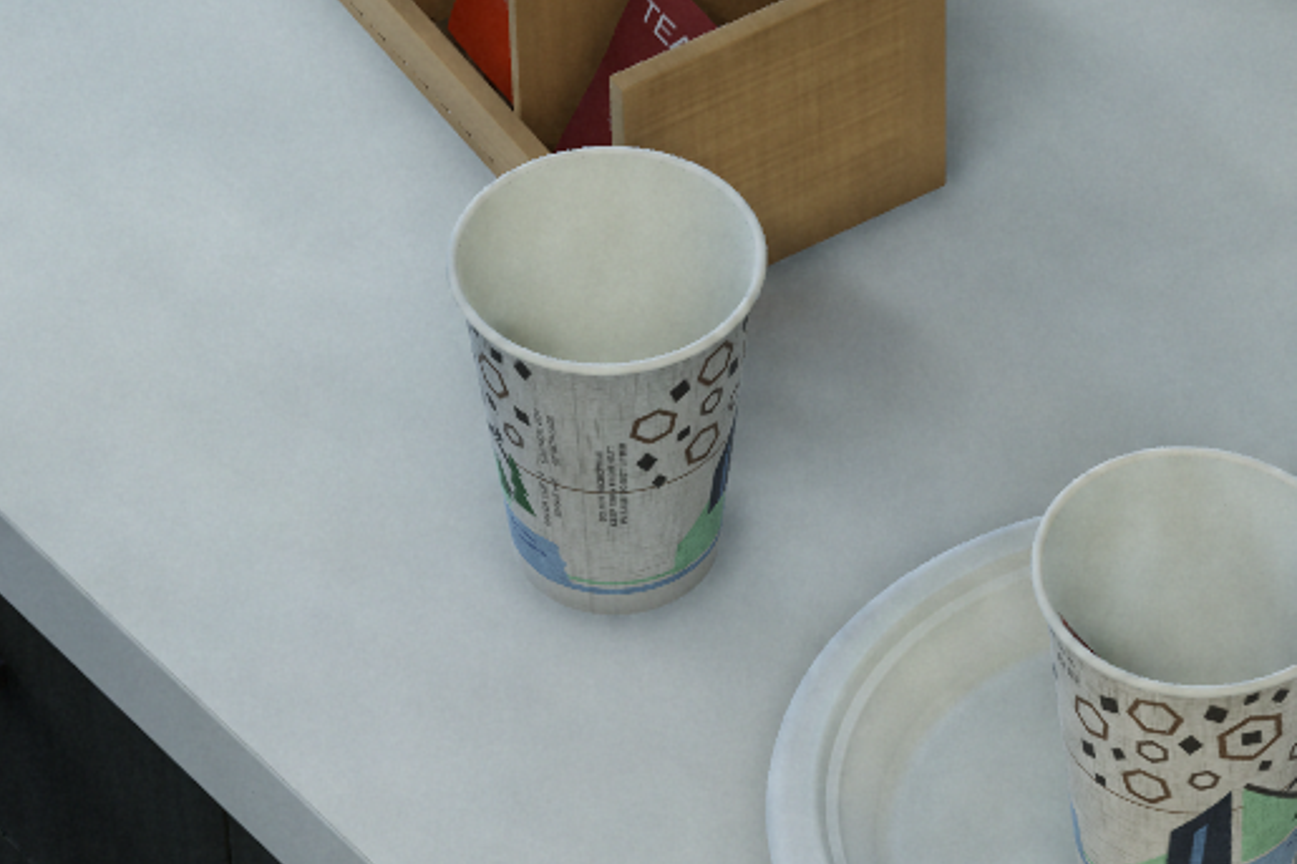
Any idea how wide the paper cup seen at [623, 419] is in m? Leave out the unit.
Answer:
0.08
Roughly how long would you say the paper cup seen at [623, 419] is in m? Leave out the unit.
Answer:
0.13
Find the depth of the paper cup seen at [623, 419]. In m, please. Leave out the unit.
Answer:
2.12
